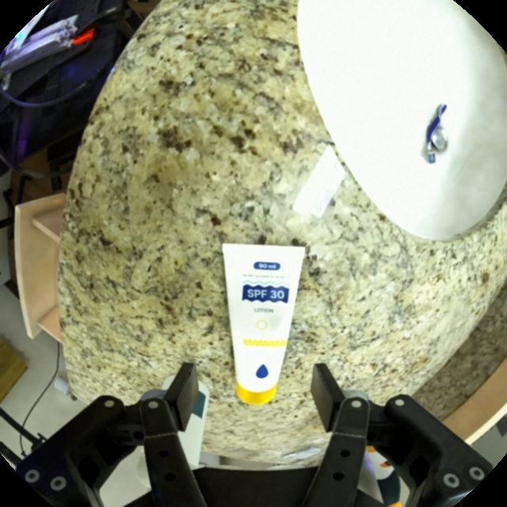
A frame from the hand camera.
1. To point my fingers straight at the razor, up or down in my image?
up
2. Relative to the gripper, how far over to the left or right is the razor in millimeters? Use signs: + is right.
305
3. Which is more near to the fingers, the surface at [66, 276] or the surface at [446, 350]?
surface at [66, 276]
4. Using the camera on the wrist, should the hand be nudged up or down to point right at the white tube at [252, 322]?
up
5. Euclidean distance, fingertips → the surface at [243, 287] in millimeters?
64
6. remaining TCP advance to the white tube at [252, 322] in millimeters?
50
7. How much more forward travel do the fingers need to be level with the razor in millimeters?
130
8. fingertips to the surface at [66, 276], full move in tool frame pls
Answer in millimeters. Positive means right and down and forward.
-199, -43, 59
